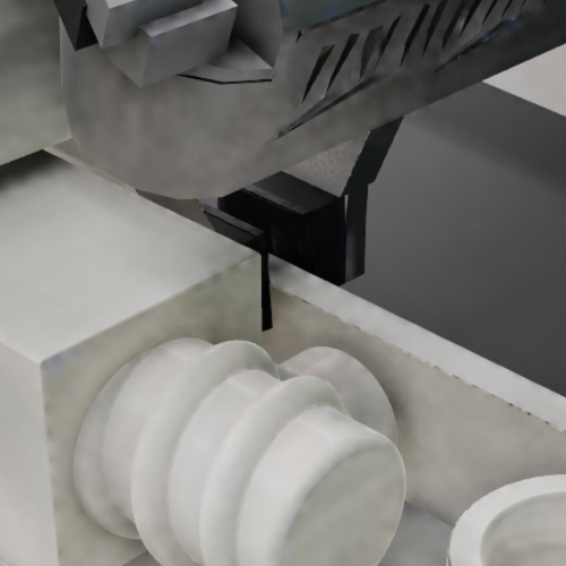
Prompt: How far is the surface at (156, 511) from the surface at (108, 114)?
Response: 0.042 m

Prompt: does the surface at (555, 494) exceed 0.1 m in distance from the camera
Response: yes

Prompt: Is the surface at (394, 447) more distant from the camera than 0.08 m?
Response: yes

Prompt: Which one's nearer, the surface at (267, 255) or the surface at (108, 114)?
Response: the surface at (108, 114)

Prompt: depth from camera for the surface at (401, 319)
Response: 0.239 m

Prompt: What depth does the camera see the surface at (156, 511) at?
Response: 0.168 m

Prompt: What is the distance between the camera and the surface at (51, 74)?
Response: 0.193 m

